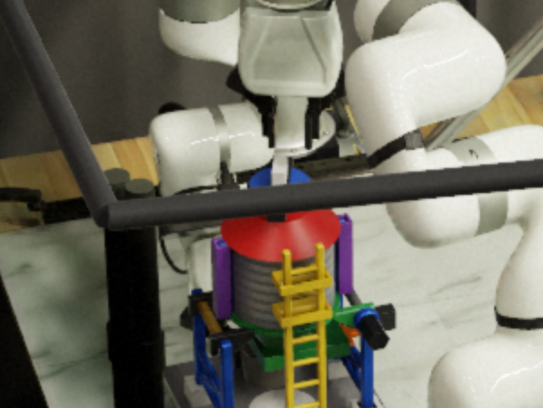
distance camera the ladder seen at x=320, y=345
approx. 4.04 m

The curved wall panel seen at x=260, y=282 and the point at x=98, y=24: which is further from the camera?
the point at x=98, y=24

Camera distance of the ribbed curved panel seen at x=222, y=293?
approx. 4.05 m

Next, the distance between the ladder seen at x=320, y=345 and the ribbed curved panel seen at x=222, y=293.
approx. 0.12 m

How far does the curved wall panel seen at x=260, y=282 sit from the trestle seen at x=367, y=361?
approx. 0.16 m

